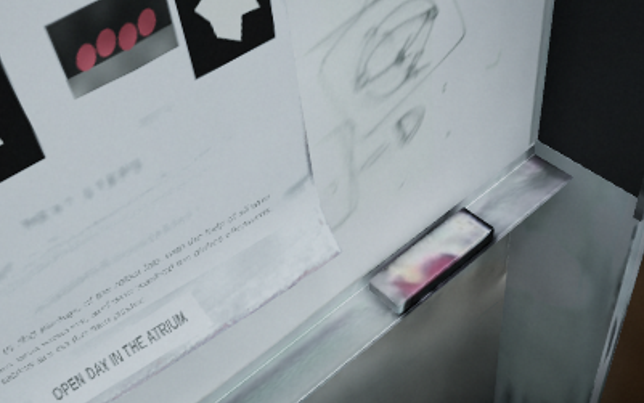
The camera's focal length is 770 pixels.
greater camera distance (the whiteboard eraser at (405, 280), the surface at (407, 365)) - the surface at (407, 365)
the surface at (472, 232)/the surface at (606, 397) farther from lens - the surface at (606, 397)
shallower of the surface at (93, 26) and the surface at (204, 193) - the surface at (93, 26)
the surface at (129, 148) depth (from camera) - 0.488 m
